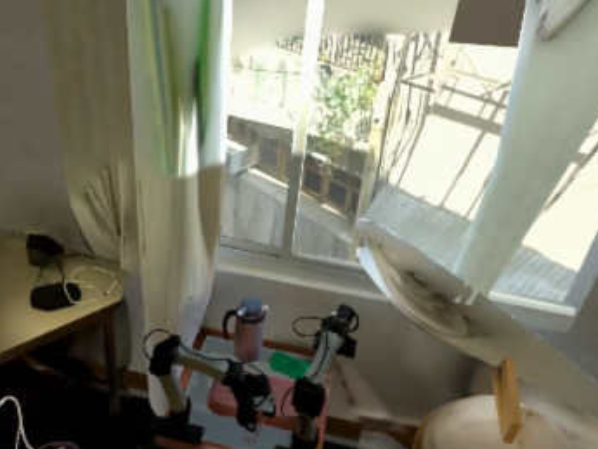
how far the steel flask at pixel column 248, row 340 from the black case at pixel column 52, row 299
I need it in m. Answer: 0.79 m
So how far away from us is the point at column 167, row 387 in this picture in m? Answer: 1.97 m
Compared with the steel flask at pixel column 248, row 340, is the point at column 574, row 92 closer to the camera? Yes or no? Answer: Yes
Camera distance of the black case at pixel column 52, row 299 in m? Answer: 2.16 m
